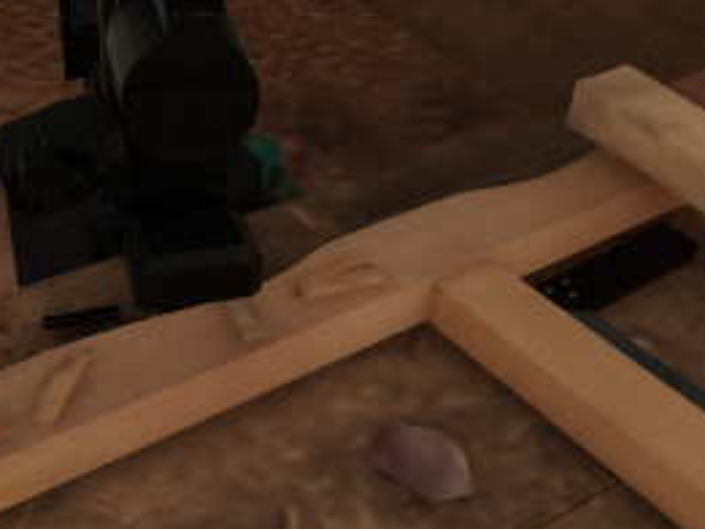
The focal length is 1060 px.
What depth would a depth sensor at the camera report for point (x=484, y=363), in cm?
approx. 59.6 centimetres
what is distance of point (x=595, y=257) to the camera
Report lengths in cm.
approx. 67.5 centimetres
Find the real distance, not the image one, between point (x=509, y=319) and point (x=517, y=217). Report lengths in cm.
approx. 10.1 centimetres
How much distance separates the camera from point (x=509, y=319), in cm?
approx. 58.7 centimetres
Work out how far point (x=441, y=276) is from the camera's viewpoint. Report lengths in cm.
approx. 61.4 centimetres
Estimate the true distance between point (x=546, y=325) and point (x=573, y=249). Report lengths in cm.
approx. 12.0 centimetres
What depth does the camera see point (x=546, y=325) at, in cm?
approx. 58.6 centimetres
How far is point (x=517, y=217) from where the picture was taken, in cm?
approx. 66.7 centimetres
